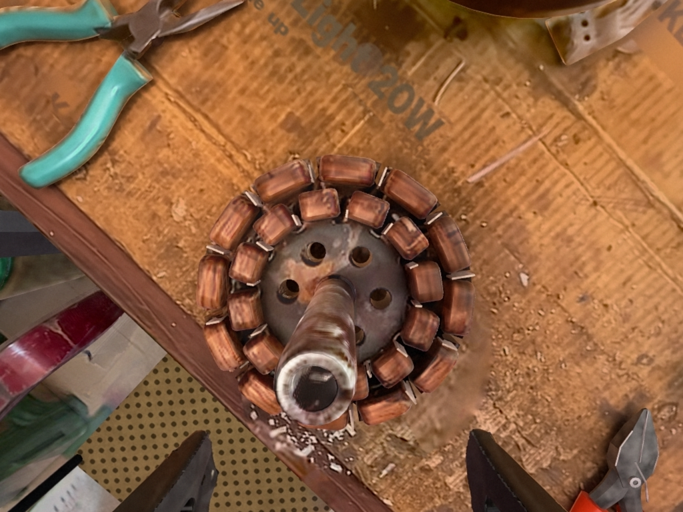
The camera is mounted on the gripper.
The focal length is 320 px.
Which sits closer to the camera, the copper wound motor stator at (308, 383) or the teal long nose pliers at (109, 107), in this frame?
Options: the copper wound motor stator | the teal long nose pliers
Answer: the copper wound motor stator
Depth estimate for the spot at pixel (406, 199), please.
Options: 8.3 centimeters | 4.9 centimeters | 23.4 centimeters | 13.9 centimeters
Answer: 13.9 centimeters
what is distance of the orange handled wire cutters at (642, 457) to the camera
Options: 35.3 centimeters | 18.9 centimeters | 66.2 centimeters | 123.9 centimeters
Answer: 18.9 centimeters
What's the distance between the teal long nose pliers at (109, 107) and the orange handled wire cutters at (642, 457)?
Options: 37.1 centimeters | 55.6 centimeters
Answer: 37.1 centimeters
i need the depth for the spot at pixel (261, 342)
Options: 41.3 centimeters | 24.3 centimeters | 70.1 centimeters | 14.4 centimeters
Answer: 14.4 centimeters
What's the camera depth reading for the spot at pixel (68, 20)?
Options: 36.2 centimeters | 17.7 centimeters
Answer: 17.7 centimeters
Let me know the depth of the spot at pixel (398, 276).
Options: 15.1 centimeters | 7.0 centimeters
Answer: 15.1 centimeters
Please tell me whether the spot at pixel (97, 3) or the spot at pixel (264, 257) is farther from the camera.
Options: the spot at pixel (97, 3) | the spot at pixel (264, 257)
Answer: the spot at pixel (97, 3)
